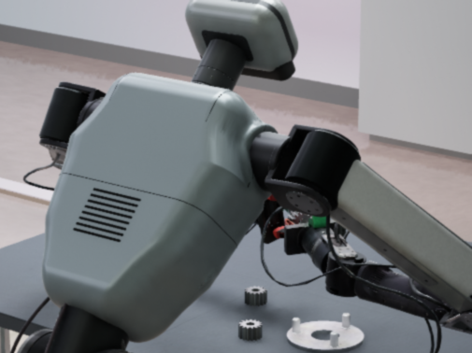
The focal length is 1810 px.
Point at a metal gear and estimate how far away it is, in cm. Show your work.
Position in the image: (250, 331)
Endpoints: (238, 330), (261, 330)
Apparent size = 261 - 238 = 23 px
True size ≈ 4.2 cm
Distance = focal length × true size / apparent size = 1810 × 4.2 / 23 = 330.5 cm
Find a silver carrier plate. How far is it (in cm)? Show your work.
Position in the image: (299, 340)
Endpoints: (286, 338), (361, 331)
Apparent size = √((361 - 286)² + (338 - 331)²) = 75 px
True size ≈ 13.8 cm
Distance = focal length × true size / apparent size = 1810 × 13.8 / 75 = 333.0 cm
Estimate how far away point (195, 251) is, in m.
2.686
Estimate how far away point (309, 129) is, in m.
2.701
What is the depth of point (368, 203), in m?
2.683
